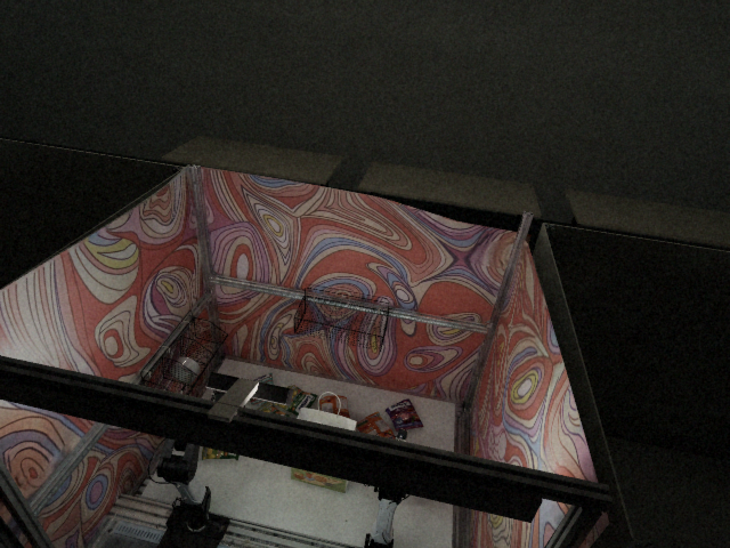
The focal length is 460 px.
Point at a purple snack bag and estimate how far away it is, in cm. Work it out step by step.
Position in the image: (400, 414)
Opposite edges: (396, 404), (410, 429)
Apparent span = sqrt((410 - 396)^2 + (429 - 404)^2) = 29 px
True span ≈ 12.5 cm
Depth = focal length * true span / apparent span = 460 * 12.5 / 29 = 198.3 cm
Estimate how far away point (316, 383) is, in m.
2.105
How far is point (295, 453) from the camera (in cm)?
78.0
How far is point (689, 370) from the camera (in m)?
1.750
